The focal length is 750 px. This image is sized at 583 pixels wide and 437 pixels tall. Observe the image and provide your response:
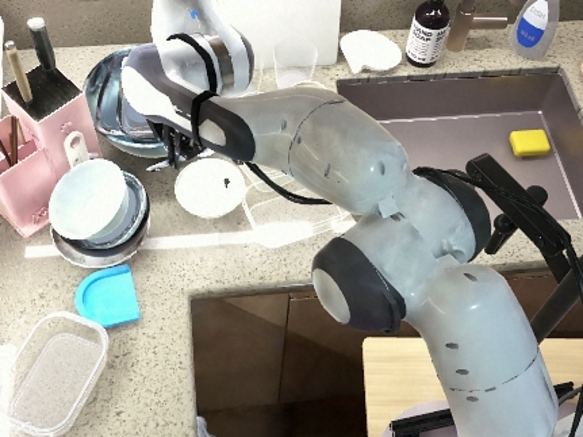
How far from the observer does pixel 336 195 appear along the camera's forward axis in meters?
0.797

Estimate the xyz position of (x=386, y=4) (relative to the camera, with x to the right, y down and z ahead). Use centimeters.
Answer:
(20.7, -46.7, 163.0)

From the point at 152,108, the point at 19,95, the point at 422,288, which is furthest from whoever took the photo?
the point at 19,95

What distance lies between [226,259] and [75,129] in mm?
351

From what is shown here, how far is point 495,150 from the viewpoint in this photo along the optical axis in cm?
172.5

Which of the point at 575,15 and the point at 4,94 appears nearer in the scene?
the point at 4,94

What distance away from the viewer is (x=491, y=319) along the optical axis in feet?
2.403

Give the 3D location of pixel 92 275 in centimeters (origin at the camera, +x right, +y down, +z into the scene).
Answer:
(-35.1, 10.0, 131.6)

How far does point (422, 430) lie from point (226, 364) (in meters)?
0.582

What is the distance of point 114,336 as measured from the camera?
127.3cm

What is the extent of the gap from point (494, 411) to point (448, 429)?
534mm

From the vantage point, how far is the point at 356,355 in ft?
5.743

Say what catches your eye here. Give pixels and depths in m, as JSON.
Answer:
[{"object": "black handled knife", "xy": [41, 33], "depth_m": 1.171}, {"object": "glass", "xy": [303, 53], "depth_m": 1.565}, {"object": "pale bowl", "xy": [100, 192], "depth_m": 1.343}, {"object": "clear plastic container", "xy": [27, 387], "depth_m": 1.214}]

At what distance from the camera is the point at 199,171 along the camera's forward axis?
1.409 metres

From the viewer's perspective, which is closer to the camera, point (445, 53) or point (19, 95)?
point (19, 95)

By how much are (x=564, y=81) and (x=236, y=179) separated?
0.795 meters

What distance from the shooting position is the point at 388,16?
166.2cm

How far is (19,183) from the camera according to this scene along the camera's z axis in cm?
127.7
